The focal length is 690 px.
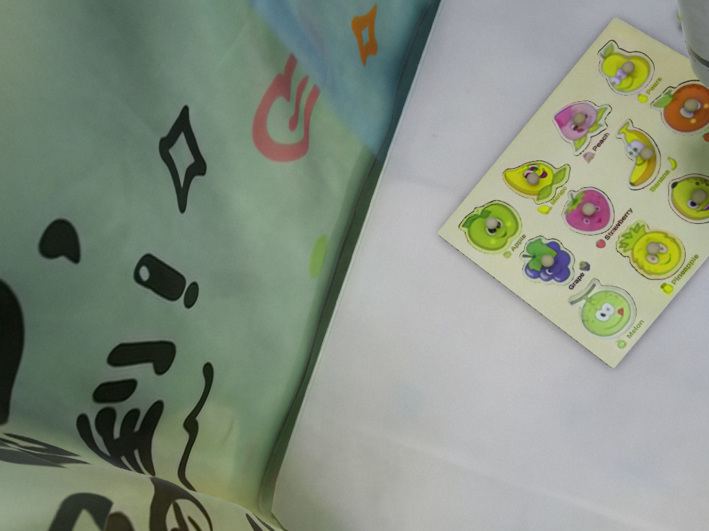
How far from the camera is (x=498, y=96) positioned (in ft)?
2.507

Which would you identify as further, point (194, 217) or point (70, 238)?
point (194, 217)

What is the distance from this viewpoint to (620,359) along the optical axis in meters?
0.678

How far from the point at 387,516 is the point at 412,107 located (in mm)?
447

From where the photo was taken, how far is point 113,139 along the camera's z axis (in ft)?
1.253

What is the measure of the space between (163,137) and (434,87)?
0.424 m

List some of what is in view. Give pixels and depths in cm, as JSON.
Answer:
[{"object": "fruit puzzle board", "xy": [580, 308], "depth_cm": 69.9}]

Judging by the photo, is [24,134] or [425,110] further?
[425,110]

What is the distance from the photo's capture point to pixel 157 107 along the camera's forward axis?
43.4cm

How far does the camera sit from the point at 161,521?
32.4 centimetres

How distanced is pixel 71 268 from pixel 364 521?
45.7 cm

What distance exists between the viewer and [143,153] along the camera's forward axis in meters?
0.413

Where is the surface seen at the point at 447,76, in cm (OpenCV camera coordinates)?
(10.5, -21.5, 78.3)

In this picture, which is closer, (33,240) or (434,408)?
(33,240)

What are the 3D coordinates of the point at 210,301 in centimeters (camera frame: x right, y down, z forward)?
(-11.2, 2.8, 53.1)

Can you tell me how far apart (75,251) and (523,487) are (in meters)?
0.499

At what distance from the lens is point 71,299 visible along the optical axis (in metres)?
0.395

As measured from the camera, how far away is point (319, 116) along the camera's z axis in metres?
0.655
